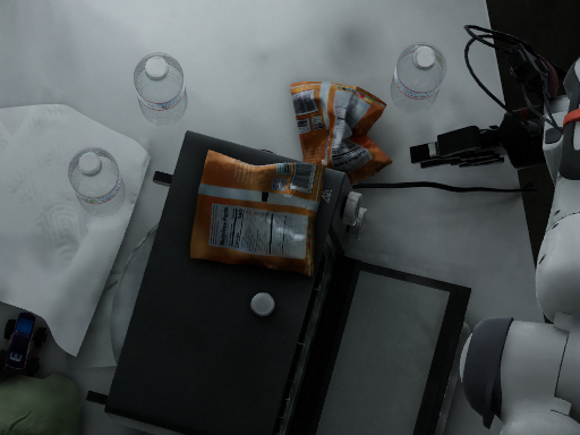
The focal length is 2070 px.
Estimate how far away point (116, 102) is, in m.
2.727
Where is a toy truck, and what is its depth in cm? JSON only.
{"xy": [18, 335], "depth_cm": 262.1}
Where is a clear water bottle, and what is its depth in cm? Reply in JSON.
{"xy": [172, 105], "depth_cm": 262.0}
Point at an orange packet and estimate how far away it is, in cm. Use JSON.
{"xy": [332, 141], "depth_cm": 266.6}
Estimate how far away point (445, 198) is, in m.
2.710
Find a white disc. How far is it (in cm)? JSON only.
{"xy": [263, 307], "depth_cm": 246.6}
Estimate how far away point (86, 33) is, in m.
2.744
